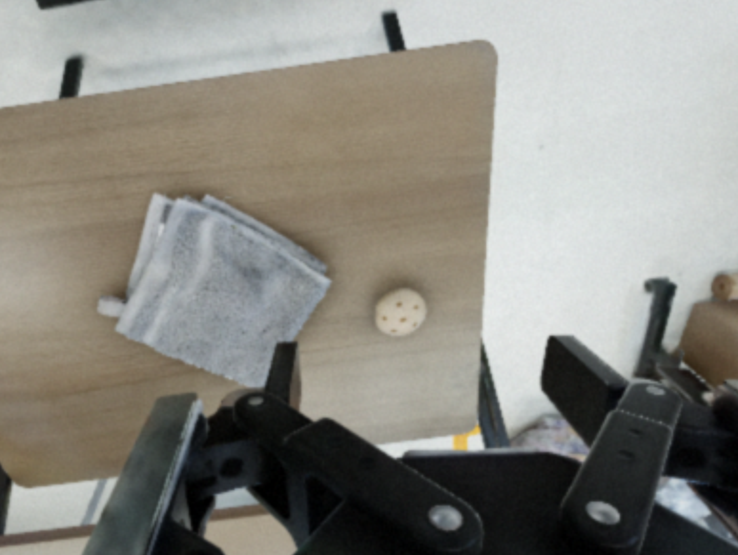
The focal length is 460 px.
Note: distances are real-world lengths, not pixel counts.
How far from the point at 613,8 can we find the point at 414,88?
35.35 inches

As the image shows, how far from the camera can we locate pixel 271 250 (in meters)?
0.460

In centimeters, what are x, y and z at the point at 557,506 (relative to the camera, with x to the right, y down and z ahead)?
(3.4, 4.2, 8.2)

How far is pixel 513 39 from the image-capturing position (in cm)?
107.9

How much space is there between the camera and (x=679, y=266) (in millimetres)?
1370

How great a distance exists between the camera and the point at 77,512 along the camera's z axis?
1533mm

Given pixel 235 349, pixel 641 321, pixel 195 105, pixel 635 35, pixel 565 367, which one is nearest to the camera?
pixel 565 367

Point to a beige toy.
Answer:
(391, 313)

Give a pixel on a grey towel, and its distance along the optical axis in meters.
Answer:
(256, 285), 0.458 meters

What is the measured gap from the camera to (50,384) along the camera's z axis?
1.619 ft

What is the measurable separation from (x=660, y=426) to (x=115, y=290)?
0.489 meters

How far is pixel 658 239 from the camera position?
4.351 ft

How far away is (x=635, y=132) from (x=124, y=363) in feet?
4.030

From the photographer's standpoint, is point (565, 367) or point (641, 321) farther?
point (641, 321)

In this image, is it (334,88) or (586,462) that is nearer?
(586,462)

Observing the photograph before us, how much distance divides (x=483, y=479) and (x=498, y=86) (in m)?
1.152

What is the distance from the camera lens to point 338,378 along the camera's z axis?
53.9 centimetres

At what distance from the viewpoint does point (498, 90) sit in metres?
1.117

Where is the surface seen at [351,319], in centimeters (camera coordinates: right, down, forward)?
(-2.2, 5.1, 50.7)
